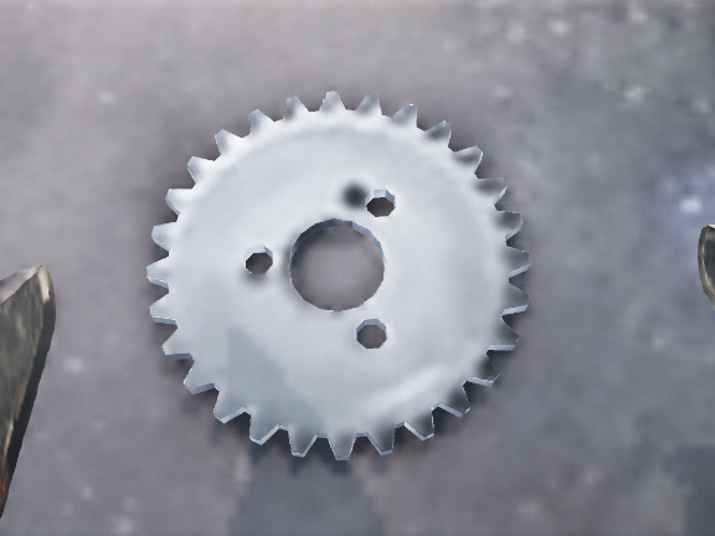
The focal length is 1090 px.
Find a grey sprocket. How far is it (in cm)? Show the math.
Position in the image: (435, 278)
Edge pixels: (219, 155), (470, 406)
Span in the image = √((470 − 219)² + (406 − 155)²) = 355 px
True span ≈ 5.9 cm
Depth = focal length × true span / span in the image = 1090 × 5.9 / 355 = 18.1 cm
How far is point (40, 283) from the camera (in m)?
0.13
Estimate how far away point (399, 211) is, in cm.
18.1
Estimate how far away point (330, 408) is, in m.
0.17
